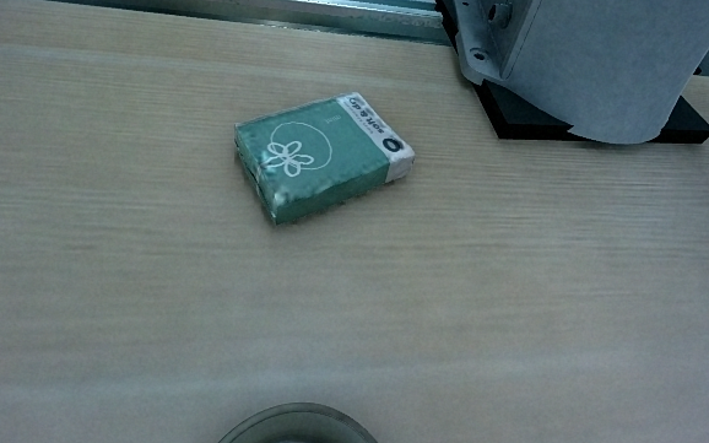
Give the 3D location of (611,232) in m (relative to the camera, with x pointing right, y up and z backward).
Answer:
(0.148, -0.006, -0.235)

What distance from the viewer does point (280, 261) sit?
194mm

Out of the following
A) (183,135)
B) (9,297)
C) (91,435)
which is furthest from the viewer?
(183,135)

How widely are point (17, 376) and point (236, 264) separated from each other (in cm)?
7.9

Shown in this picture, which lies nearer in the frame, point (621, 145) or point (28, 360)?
point (28, 360)

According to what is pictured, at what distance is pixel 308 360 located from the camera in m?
0.171

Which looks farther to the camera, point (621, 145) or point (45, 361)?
point (621, 145)

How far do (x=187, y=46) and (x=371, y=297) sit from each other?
208mm

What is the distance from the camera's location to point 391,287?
19.4 centimetres

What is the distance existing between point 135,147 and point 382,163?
0.412ft

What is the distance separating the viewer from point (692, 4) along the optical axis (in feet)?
0.684

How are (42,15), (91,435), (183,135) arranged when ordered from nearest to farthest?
(91,435)
(183,135)
(42,15)

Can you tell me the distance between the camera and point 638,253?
229 mm

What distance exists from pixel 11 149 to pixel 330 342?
0.581 ft

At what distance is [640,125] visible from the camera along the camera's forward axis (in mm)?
264

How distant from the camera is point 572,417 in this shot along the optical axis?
6.73 inches

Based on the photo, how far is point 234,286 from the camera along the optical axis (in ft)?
0.605

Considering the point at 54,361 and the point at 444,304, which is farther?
the point at 444,304

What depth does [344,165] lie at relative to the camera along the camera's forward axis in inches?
8.17

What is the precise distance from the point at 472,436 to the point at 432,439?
1.6 centimetres

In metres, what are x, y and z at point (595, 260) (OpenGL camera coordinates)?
(0.129, -0.021, -0.221)

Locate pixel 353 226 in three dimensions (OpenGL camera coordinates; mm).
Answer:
(0, -2, -212)

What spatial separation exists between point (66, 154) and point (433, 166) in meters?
0.188
